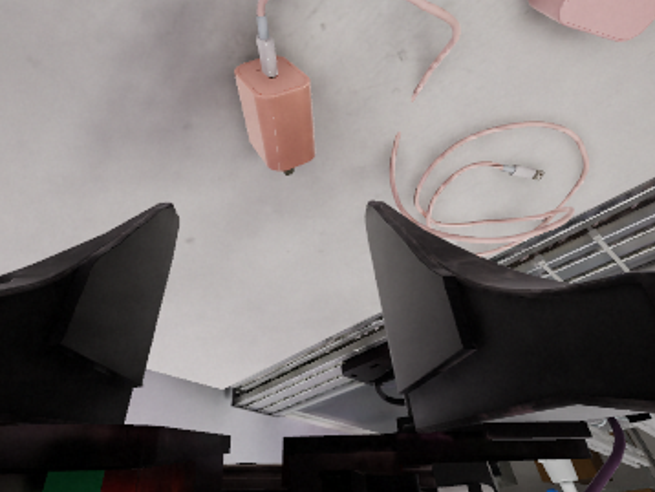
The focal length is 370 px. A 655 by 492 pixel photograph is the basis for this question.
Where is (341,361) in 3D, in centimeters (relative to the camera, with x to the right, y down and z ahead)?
(1.3, 14.5, 49.5)

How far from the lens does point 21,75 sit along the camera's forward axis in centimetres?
16.9

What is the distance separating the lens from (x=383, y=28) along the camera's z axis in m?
0.18

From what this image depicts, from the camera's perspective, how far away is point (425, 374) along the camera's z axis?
10.0cm

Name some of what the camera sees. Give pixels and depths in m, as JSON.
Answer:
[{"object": "pink plug", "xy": [284, 147], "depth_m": 0.172}, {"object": "pink charging cable", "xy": [529, 174], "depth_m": 0.255}]

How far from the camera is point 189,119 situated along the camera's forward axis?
20.1cm

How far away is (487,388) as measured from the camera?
7.5cm

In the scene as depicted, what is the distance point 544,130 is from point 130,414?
0.56 meters

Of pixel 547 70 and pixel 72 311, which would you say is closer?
pixel 72 311

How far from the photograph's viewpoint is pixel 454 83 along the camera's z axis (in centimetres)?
20.4

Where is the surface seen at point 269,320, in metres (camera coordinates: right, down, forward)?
(-0.064, 0.077, 0.392)

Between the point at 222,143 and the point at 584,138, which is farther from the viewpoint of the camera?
the point at 584,138

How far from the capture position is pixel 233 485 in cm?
10.1

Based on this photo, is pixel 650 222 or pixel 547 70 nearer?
pixel 547 70

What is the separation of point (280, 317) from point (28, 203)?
24.4cm

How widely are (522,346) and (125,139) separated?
0.23 metres

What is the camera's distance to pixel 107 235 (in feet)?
0.34

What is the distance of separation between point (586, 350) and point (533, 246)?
0.35 m
